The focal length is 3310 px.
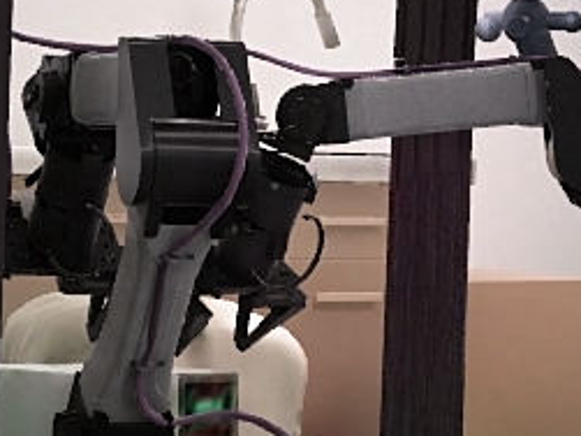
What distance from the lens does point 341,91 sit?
2.94 m

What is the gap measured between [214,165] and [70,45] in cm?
26.1

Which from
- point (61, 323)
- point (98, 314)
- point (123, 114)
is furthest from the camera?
point (61, 323)

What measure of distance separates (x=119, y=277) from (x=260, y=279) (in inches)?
20.92

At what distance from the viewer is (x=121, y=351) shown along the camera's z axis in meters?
2.46

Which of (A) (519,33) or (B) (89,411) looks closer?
(B) (89,411)

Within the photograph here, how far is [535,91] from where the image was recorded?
2946mm

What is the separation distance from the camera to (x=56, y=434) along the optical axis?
2532 mm

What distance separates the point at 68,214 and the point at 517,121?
0.49 metres

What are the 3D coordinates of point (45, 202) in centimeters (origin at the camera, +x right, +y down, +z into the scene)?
(-19.8, -1.2, 267.3)

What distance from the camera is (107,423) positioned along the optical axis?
249.4 cm

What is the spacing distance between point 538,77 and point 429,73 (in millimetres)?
98

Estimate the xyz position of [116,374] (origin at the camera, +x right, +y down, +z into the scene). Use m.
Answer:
(-0.130, 0.117, 2.472)

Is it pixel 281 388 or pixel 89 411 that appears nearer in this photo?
pixel 89 411

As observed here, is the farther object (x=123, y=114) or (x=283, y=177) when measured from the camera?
(x=283, y=177)

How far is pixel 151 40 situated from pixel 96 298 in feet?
1.42

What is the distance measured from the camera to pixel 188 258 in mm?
2411

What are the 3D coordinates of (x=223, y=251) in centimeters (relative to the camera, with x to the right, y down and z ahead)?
(-6.1, 3.0, 299.0)

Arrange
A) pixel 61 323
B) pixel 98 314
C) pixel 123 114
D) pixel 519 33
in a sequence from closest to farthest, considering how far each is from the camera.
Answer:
pixel 123 114, pixel 98 314, pixel 519 33, pixel 61 323

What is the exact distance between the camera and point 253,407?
4.93 metres

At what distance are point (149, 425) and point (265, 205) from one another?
1.594ft

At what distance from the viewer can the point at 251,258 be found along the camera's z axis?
2979 mm

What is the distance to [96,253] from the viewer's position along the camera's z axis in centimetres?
271.2
